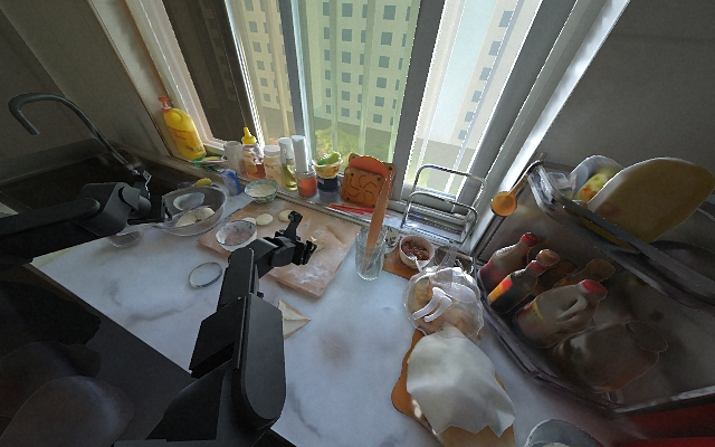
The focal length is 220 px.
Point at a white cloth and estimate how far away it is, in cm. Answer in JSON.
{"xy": [441, 389], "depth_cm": 39.8}
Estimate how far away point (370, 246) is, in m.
0.61
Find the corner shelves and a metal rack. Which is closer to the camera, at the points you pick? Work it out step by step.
Corner shelves: pixel (566, 220), depth: about 36.8 cm
Metal rack: pixel (468, 228), depth: about 69.7 cm
Depths: 36.8 < 69.7
Closer: corner shelves
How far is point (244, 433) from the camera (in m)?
0.23
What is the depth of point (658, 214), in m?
0.29
